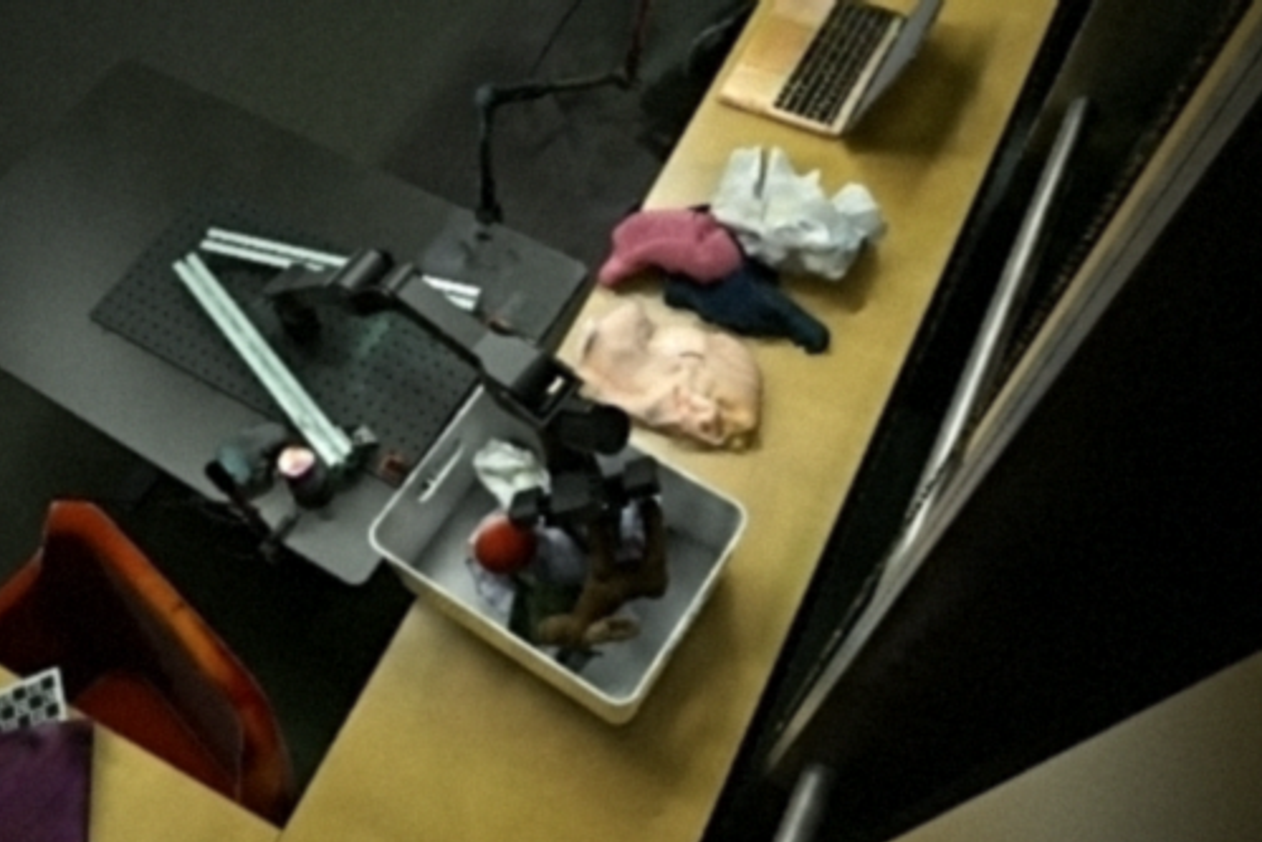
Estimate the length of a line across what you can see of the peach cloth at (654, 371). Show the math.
True span ≈ 27.3 cm
Opposite edges: (576, 343), (761, 410)
Apparent span = sqrt((761 - 576)^2 + (410 - 343)^2) = 197 px
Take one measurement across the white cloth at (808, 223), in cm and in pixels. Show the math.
True span ≈ 24.8 cm
Opposite edges: (715, 181), (867, 250)
Apparent span = sqrt((867 - 715)^2 + (250 - 181)^2) = 167 px
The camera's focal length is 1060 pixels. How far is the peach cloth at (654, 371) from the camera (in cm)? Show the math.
Depth = focal length * true span / apparent span = 1060 * 27.3 / 197 = 146.9 cm
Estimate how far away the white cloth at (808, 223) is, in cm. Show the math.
Depth = focal length * true span / apparent span = 1060 * 24.8 / 167 = 157.4 cm
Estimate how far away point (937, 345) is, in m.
2.055
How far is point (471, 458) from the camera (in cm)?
145.9
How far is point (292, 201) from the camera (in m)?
1.756
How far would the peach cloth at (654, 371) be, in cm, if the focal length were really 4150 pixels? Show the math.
Depth = focal length * true span / apparent span = 4150 * 27.3 / 197 = 575.1 cm
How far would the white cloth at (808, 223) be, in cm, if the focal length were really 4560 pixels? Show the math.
Depth = focal length * true span / apparent span = 4560 * 24.8 / 167 = 677.2 cm
